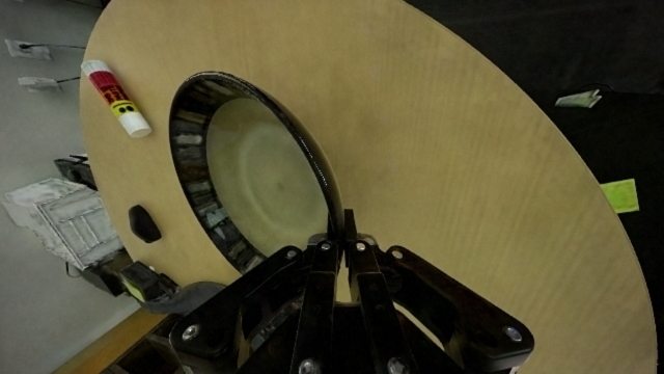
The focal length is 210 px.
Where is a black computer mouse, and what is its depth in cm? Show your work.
Pixel: (143, 224)
Endpoints: (131, 207), (152, 241)
Span in the image = sqrt((152 - 131)**2 + (241 - 207)**2) = 40 px
Physical span ~ 8.9 cm
Distance from the camera = focal length * physical span / span in the image = 210 * 8.9 / 40 = 46.7 cm
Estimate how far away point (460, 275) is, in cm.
21.7
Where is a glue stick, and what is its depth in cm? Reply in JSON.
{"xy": [105, 76], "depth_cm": 31.4}
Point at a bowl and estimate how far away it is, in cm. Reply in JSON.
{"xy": [250, 153], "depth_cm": 21.8}
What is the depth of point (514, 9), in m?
0.610
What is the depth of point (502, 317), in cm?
7.8
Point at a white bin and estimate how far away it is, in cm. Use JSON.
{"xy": [50, 202], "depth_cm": 86.8}
